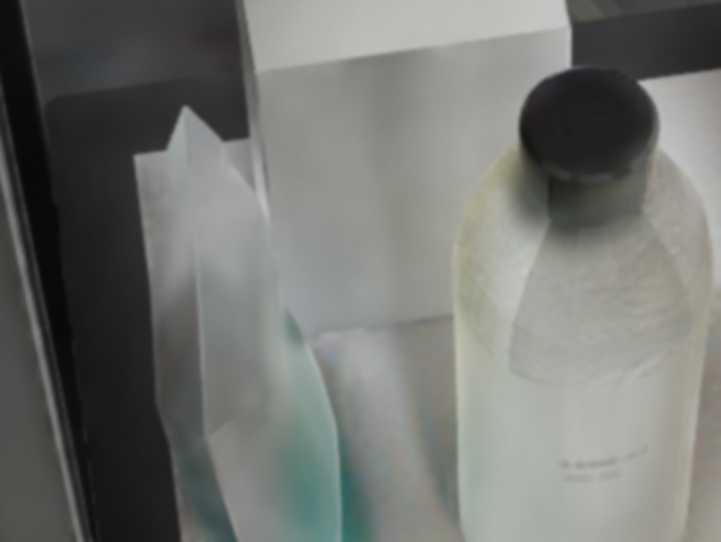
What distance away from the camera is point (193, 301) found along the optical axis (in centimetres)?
114.5

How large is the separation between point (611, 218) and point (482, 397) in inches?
4.27

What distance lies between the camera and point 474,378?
3.914 ft

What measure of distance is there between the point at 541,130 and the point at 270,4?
0.170 meters

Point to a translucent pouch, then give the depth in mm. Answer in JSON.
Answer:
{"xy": [222, 423], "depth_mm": 1121}

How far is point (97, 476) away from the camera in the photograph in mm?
1334

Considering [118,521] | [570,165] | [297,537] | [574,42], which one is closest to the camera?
[570,165]

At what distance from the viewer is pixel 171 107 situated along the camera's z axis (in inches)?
55.65

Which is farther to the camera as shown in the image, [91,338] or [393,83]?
[91,338]

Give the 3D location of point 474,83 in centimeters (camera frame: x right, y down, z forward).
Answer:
(3.8, -6.3, 125.0)

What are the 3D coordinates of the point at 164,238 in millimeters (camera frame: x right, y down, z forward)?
(-62, -10, 1182)

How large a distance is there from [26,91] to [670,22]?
0.823 ft

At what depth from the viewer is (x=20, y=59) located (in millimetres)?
1341

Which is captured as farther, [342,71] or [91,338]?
[91,338]

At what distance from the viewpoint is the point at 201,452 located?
1.128 m

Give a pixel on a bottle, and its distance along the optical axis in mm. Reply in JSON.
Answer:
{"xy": [541, 478], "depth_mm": 1217}

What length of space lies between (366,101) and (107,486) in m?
0.182

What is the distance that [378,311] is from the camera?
4.440 ft

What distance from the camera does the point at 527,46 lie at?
48.71 inches
